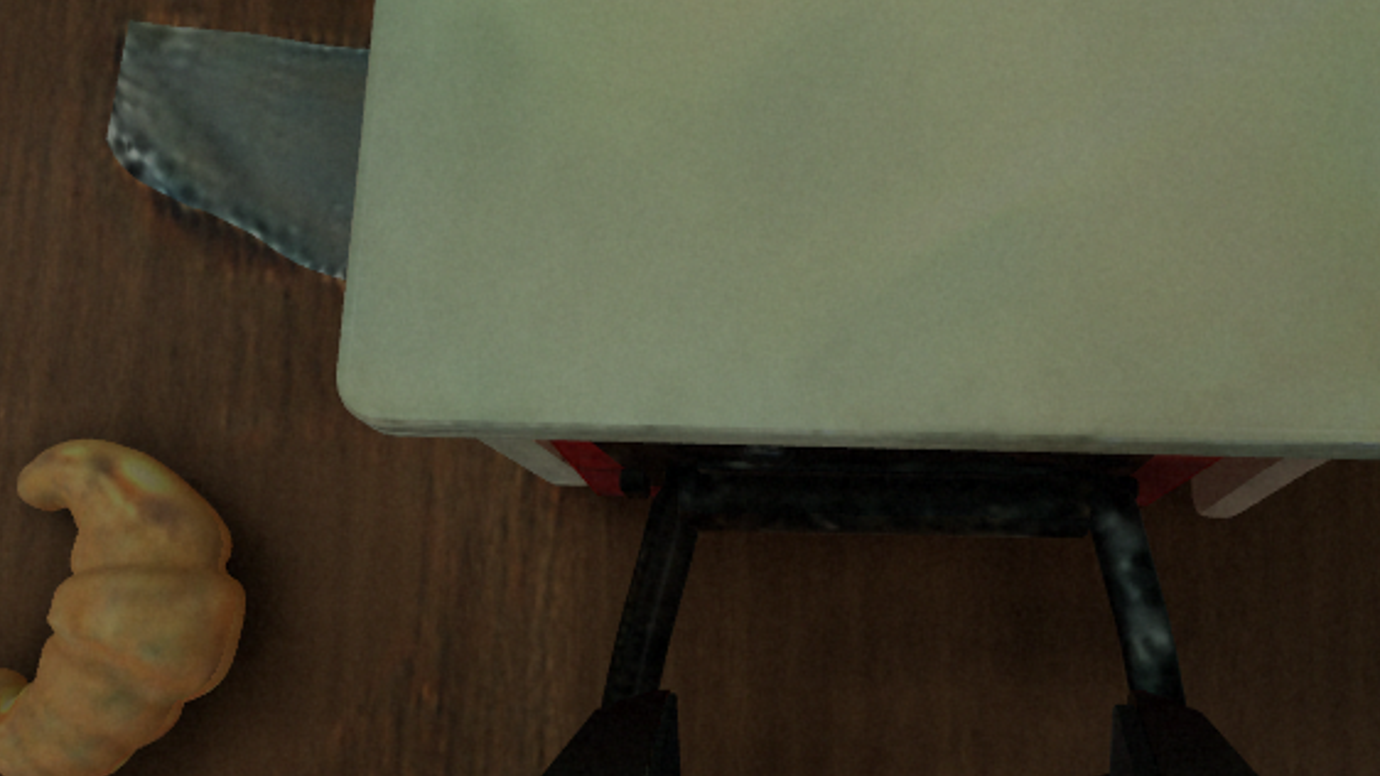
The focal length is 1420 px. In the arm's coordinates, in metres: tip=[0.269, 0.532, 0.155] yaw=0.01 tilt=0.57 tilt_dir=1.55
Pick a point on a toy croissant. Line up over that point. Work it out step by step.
Toy croissant: pixel (143, 548)
Spot straight below the gripper: (874, 755)
Error right in the image ≈ -0.136 m
Error up in the image ≈ 0.037 m
Image right, in the arm's axes = (cos(yaw), sin(yaw)) = (cos(0.01), sin(0.01)) = (1.000, 0.010)
Image up, in the arm's axes = (-sin(yaw), cos(yaw)) = (-0.010, 1.000)
Move = error right × image right + error up × image up = -0.136 × (1.000, 0.010) + 0.037 × (-0.010, 1.000) = (-0.136, 0.036) m
Target = tip + move = (0.269, 0.532) + (-0.136, 0.036) = (0.133, 0.568) m
Distance to move = √((-0.136)² + 0.036²) = 0.141 m
Lined up to begin with (within 0.02 m)? 0.141 ≥ 0.02, so no
